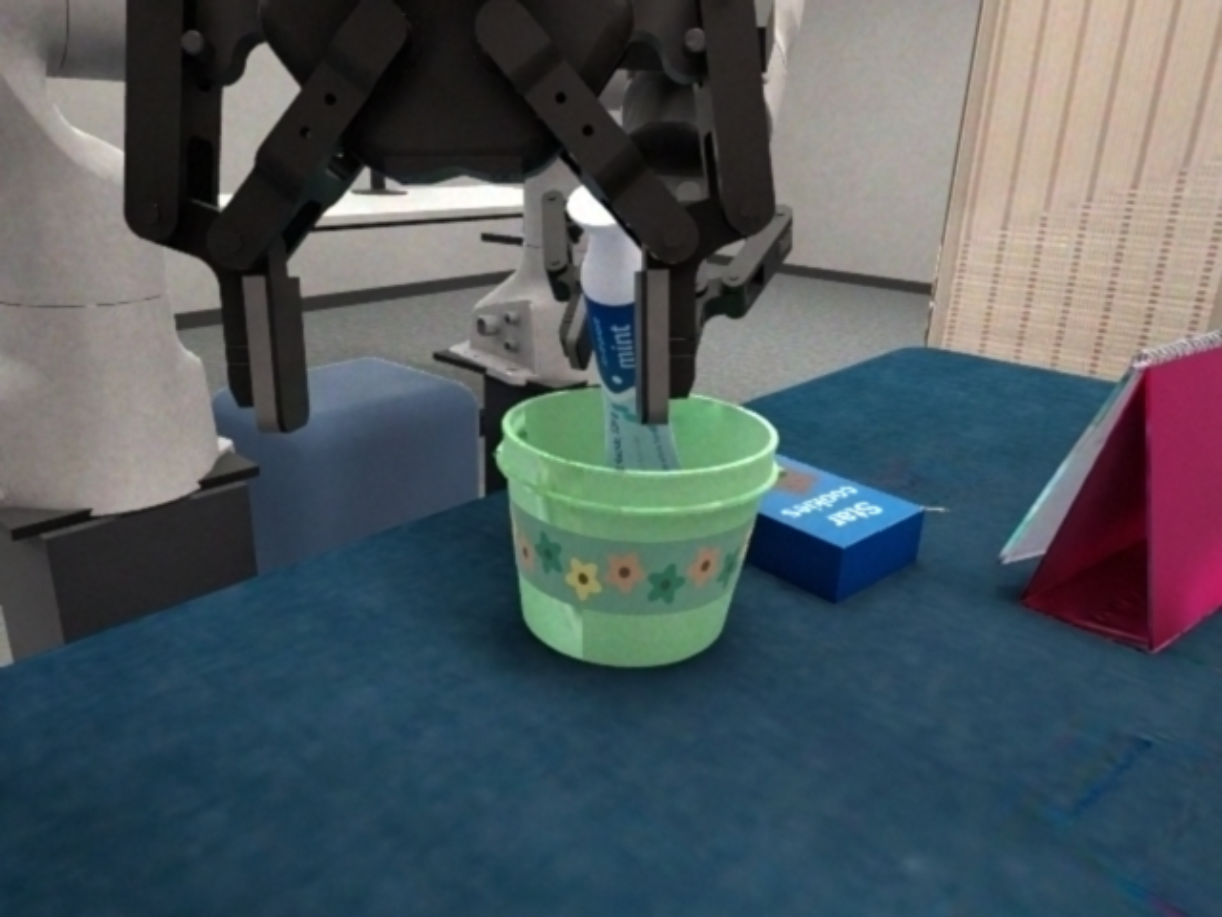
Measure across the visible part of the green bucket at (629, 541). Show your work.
Physical size ≈ 12.4 cm
Edges: (511, 521), (750, 536)
Size in the image = √((750 - 511)² + (536 - 521)²) = 239 px
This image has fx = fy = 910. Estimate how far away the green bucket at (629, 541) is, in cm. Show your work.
Depth = focal length · physical size / size in the image = 910 · 12.4 / 239 = 47.2 cm
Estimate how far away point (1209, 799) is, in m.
0.395
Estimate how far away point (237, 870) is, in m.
0.336
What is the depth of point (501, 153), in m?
0.206
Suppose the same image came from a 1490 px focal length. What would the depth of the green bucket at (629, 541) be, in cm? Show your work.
Depth = focal length · physical size / size in the image = 1490 · 12.4 / 239 = 77.3 cm
